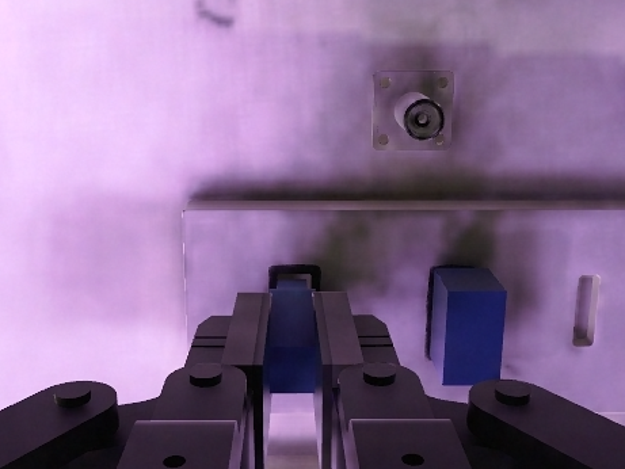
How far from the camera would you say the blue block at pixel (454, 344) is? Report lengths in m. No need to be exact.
0.16 m
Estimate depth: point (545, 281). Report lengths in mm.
178 mm
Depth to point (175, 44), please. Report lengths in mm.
169 mm
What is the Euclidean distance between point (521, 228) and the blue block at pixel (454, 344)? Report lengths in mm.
31 mm
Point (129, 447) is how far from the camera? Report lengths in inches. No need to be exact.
3 in
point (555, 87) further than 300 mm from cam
nope
